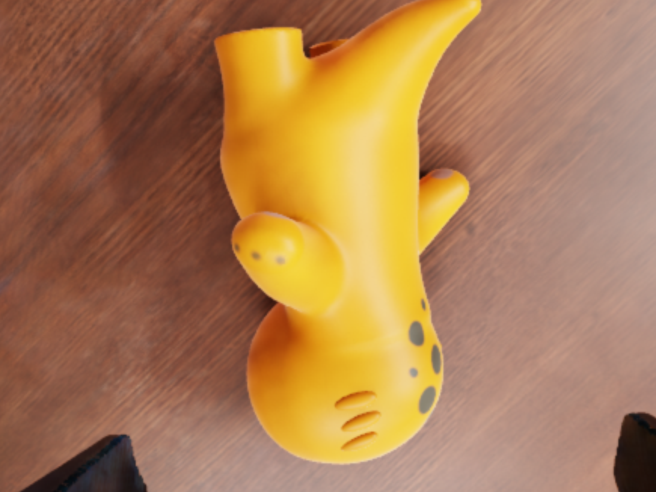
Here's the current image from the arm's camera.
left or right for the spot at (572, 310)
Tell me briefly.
Easy: right.

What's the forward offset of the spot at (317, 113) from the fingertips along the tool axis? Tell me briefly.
70 millimetres along the approach axis.

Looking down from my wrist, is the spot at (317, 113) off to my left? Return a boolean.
True

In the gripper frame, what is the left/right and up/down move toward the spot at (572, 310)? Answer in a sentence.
In the gripper's own frame, pointing the fingers straight at the spot at (572, 310) calls for a shift of 83 millimetres right and 41 millimetres down.

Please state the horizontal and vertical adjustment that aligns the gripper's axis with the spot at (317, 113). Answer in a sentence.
It's 14 millimetres left and 46 millimetres up in the gripper's frame.

